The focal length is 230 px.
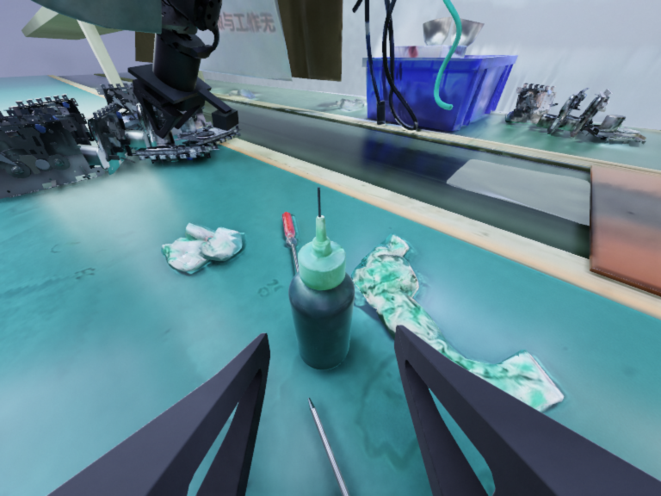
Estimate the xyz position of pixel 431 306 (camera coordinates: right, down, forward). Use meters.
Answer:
(0.080, 0.046, 0.182)

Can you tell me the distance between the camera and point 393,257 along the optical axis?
0.668 ft

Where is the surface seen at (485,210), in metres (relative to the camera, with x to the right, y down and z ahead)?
(0.210, -0.051, 0.312)

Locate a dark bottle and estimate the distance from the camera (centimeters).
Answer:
[314, 319], 10.8 centimeters

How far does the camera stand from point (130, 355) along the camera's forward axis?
0.15 meters

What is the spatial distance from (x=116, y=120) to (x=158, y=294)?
38.0 cm

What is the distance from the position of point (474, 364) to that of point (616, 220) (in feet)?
0.96

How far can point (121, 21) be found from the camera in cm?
25.8

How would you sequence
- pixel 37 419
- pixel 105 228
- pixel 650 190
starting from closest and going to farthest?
pixel 37 419
pixel 105 228
pixel 650 190

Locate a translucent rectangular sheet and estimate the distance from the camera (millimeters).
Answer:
[524,188], 354 millimeters

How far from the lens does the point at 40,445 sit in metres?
0.12

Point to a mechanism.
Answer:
[607, 127]

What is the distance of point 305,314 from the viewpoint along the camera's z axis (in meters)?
0.11

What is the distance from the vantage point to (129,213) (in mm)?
292

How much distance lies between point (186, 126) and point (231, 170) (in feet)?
0.67

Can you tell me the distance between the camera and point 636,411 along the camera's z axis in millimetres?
128

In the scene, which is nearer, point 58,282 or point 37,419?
point 37,419

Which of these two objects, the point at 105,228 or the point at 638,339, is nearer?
the point at 638,339

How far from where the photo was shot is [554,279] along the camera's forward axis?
20.2cm

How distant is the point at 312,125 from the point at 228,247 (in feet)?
1.93
